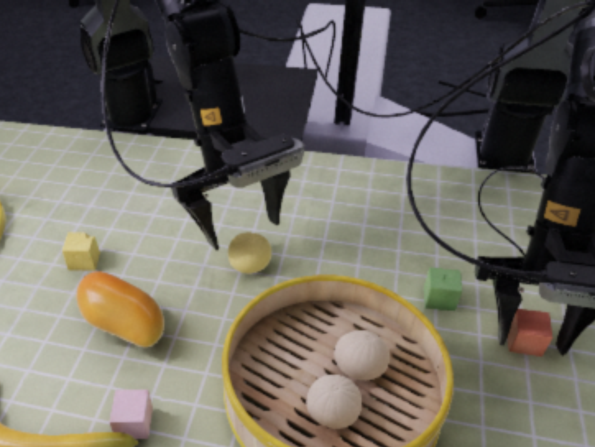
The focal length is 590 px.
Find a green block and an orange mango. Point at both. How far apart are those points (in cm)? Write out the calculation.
Green block: pixel (447, 293), depth ≈ 66.8 cm
Orange mango: pixel (129, 309), depth ≈ 63.5 cm
Gap in the image plane ≈ 35.3 cm
Depth gap = 66.8 − 63.5 = 3.3 cm
Straight-line distance = √(gap in the image plane² + depth gap²) = √(35.3² + 3.3²) = 35.5 cm
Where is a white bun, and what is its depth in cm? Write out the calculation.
Location: (364, 354)
Edges: (335, 354), (389, 354)
Apparent size = 389 − 335 = 54 px
Physical size ≈ 5.2 cm
Depth = focal length × physical size / apparent size = 590 × 5.2 / 54 = 56.8 cm
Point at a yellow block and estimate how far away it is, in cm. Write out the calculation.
Location: (84, 253)
Edges: (81, 232), (81, 271)
Apparent size = 271 − 232 = 39 px
Physical size ≈ 4.9 cm
Depth = focal length × physical size / apparent size = 590 × 4.9 / 39 = 74.1 cm
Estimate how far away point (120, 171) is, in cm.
89.0
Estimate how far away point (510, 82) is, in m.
0.784
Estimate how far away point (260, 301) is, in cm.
62.9
